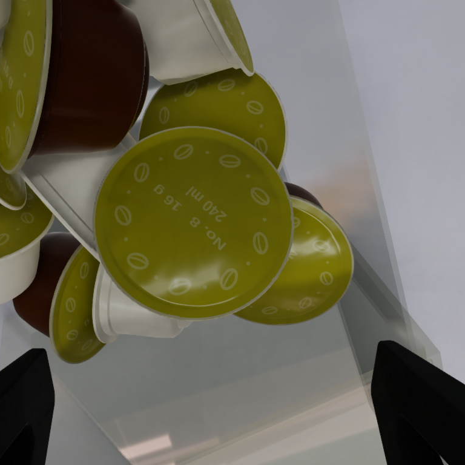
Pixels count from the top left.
Q: Measured side to side, is the green-lidded pod at column 172, row 232 larger than 4cm?
A: Yes.
Q: Estimate the distance between the camera and the green-lidded pod at column 172, row 232.
A: Approx. 14.9cm.
